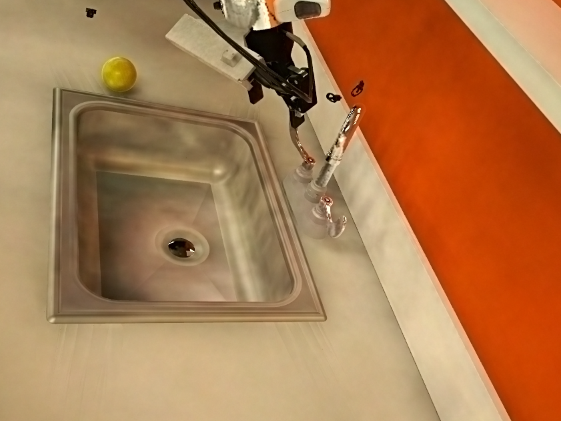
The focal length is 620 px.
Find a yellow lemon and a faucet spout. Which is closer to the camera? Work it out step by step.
Yellow lemon: at (120, 71), depth ≈ 106.9 cm
Faucet spout: at (347, 134), depth ≈ 89.4 cm
Depths: 89.4 < 106.9
Answer: faucet spout
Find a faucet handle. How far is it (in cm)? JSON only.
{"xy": [334, 230], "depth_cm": 94.3}
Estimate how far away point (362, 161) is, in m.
1.111
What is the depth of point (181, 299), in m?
0.959
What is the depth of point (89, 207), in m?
1.015
